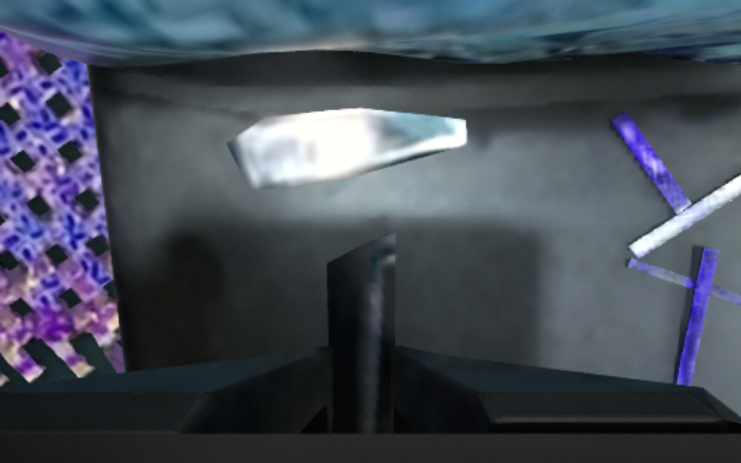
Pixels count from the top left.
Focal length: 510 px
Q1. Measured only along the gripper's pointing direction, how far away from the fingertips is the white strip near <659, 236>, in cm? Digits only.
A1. 3.3

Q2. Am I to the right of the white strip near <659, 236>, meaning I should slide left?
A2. no

